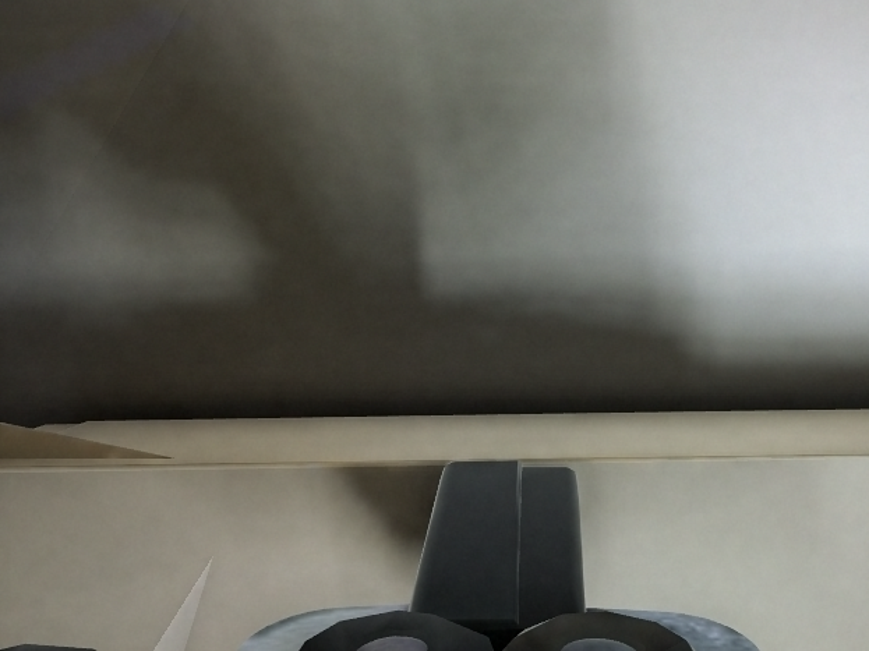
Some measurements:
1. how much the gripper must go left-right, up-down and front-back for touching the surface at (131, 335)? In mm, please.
From the current fingertip position, the surface at (131, 335) is reached by moving 49 mm left, 13 mm up and 44 mm forward.
